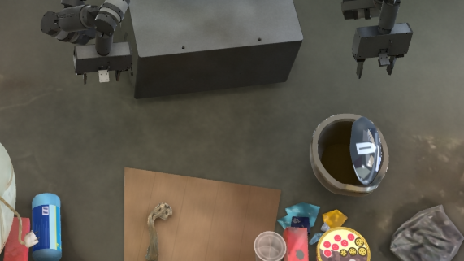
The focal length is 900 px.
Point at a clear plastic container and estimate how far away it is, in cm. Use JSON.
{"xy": [264, 248], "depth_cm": 271.9}
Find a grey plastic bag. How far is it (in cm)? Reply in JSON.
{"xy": [427, 250], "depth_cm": 293.6}
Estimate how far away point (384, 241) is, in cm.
295.9
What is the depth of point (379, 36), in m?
2.52
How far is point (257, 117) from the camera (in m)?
3.11
